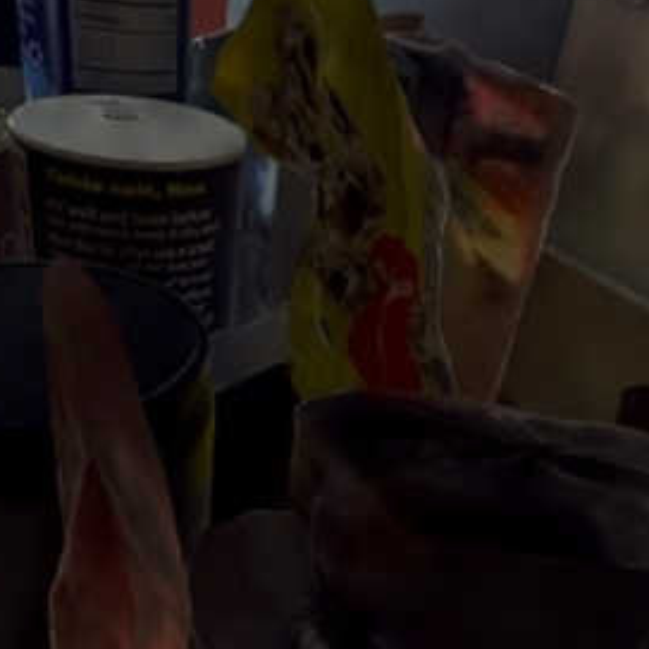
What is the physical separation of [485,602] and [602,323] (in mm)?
211

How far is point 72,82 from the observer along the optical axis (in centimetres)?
34.8

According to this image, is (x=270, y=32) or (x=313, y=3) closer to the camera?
(x=313, y=3)

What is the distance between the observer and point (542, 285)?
392mm

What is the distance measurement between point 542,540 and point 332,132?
0.453ft

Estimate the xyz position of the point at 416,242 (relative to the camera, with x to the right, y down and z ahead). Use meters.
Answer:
(0.028, -0.024, 0.237)

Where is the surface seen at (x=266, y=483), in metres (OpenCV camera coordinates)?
(-0.021, 0.060, 0.284)

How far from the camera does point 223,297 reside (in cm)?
31.2

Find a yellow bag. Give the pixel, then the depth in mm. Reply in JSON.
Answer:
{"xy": [323, 46], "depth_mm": 238}

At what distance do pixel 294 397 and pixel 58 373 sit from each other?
0.14 m

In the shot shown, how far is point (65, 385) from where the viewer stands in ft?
0.47

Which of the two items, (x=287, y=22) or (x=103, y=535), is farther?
(x=287, y=22)

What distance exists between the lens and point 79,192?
269mm

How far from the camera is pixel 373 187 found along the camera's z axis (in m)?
0.24

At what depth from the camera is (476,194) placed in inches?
13.58

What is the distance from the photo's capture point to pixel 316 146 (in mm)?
258

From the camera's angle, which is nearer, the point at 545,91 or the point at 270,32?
the point at 270,32
